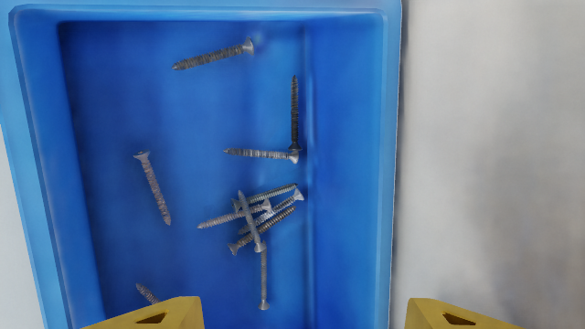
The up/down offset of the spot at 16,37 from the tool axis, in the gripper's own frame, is 5.5 cm up.
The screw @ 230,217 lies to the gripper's left.
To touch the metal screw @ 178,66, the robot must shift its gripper 4.2 cm left, 3.6 cm up and 7.3 cm forward.
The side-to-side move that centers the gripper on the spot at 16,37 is 5.8 cm left.
